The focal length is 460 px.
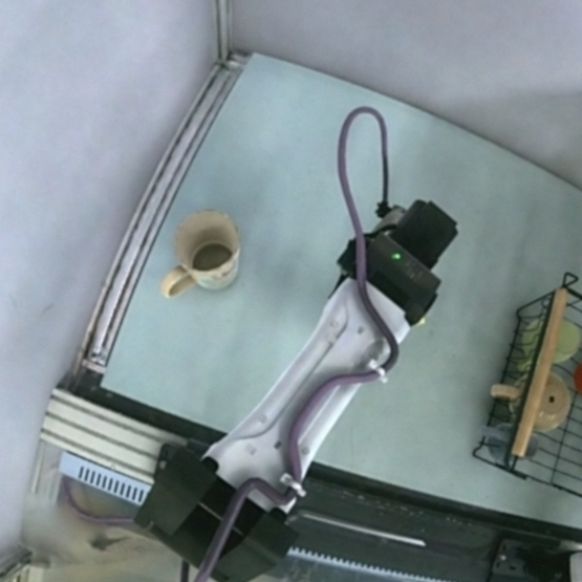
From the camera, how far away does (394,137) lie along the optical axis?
0.84 m

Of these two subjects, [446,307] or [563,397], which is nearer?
[563,397]

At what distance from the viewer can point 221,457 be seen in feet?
0.86

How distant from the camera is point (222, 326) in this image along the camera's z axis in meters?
0.74

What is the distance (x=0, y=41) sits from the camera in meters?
0.33

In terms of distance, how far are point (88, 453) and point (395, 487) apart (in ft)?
1.72

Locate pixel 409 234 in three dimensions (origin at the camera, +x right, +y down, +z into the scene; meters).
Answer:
(0.108, -0.054, 0.416)

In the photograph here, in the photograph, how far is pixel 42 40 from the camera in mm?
385

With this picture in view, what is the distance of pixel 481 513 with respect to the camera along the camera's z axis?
714mm

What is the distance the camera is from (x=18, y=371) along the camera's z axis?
0.57m

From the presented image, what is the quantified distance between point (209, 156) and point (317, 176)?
19.7 centimetres

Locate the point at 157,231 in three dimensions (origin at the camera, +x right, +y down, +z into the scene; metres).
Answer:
(-0.236, -0.109, 0.794)

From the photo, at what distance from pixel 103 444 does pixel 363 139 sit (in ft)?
2.31

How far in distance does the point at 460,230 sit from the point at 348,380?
60.8cm

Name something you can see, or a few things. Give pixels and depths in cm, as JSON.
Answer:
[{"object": "black wire dish rack", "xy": [534, 403], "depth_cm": 54.5}, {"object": "cream patterned cup", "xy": [207, 232], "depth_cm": 70.1}]

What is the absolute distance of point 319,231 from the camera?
788 mm

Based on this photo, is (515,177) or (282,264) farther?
(515,177)

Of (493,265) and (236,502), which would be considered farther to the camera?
(493,265)
